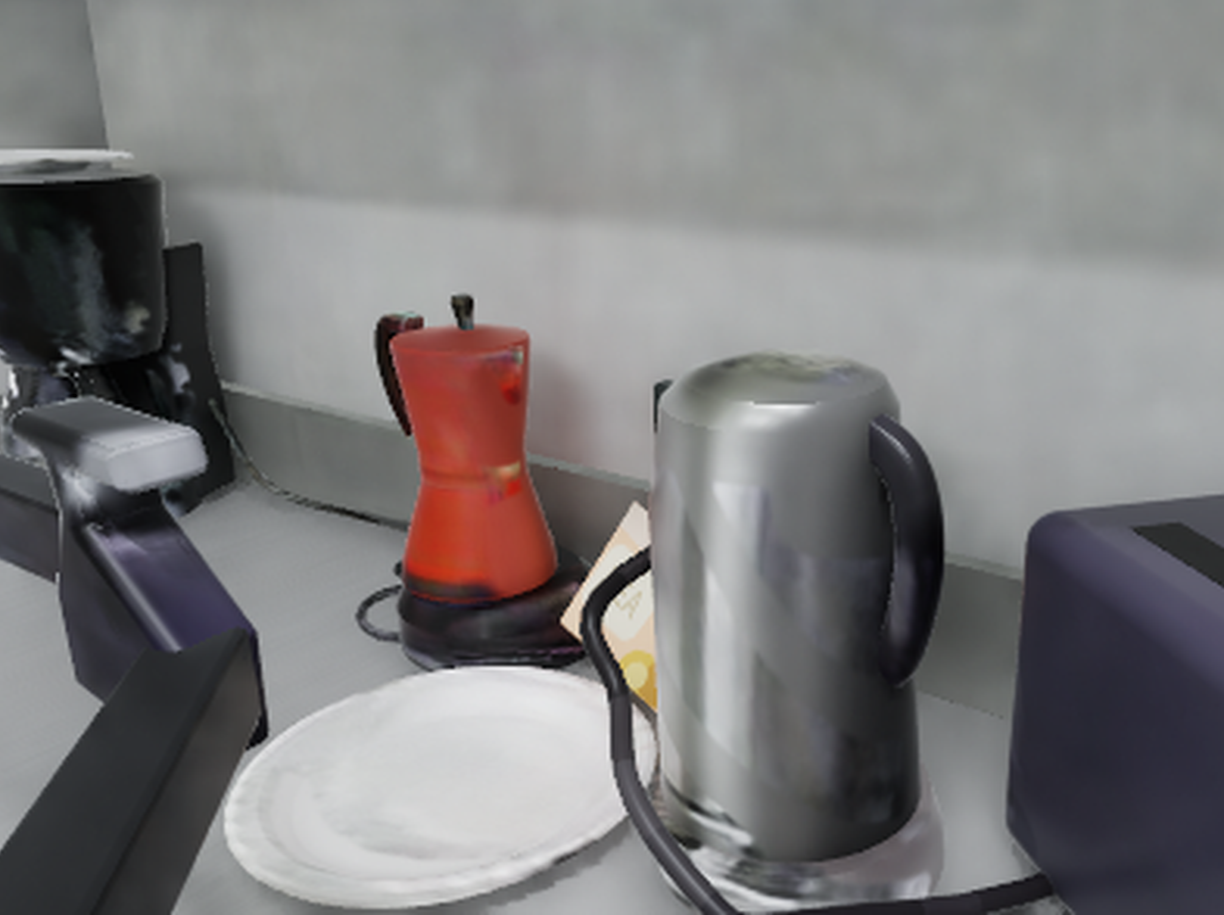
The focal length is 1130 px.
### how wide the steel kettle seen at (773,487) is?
Somewhere near 14.0cm.

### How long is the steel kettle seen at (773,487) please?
25.0cm or so.

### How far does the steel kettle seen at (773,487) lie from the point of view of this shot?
About 51.2cm.

